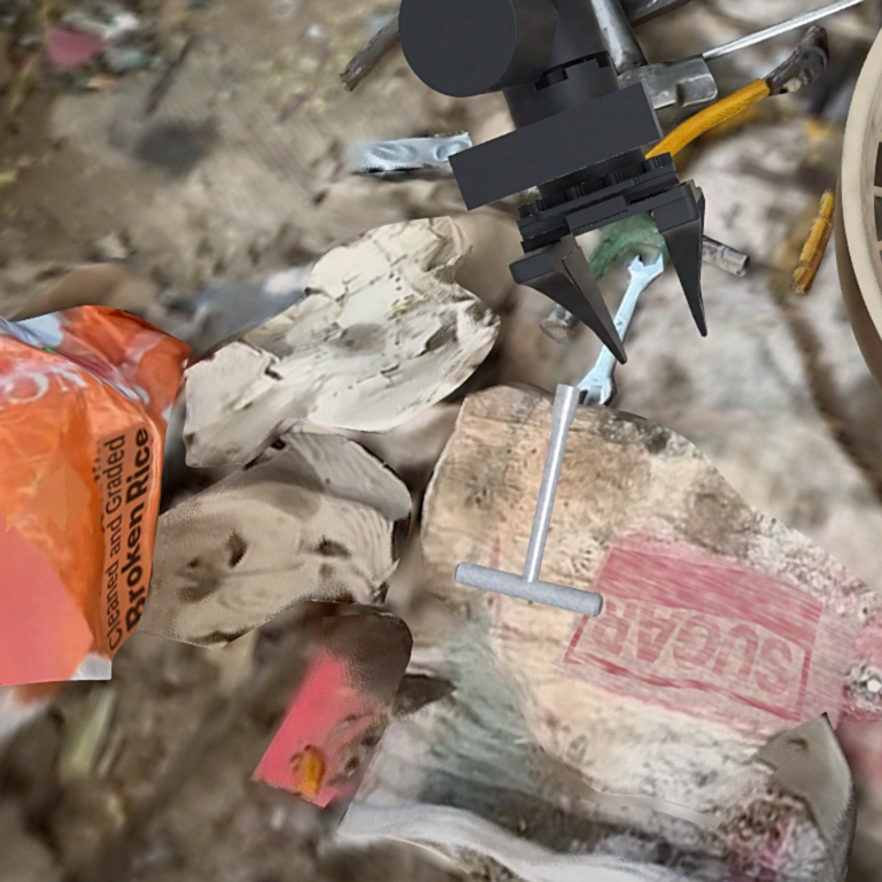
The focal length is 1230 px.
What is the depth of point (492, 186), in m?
0.538
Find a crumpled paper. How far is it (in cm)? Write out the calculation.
Pixel: (411, 319)
Opposite edges: (186, 451), (454, 281)
Size in pixels = √((454 - 186)² + (451 - 281)²) = 317 px
Physical size ≈ 24.3 cm
Depth = focal length × physical size / size in pixels = 1230 × 24.3 / 317 = 94.3 cm
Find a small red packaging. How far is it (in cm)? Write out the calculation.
Pixel: (335, 722)
Opposite edges: (297, 799), (381, 613)
Size in pixels = √((381 - 297)² + (799 - 613)²) = 204 px
Physical size ≈ 14.2 cm
Depth = focal length × physical size / size in pixels = 1230 × 14.2 / 204 = 85.6 cm
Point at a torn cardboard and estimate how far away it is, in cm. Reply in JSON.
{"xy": [339, 533], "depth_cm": 84.5}
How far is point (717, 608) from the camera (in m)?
0.775
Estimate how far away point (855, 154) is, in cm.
74.1
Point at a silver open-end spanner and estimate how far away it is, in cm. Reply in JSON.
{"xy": [634, 275], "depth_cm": 89.2}
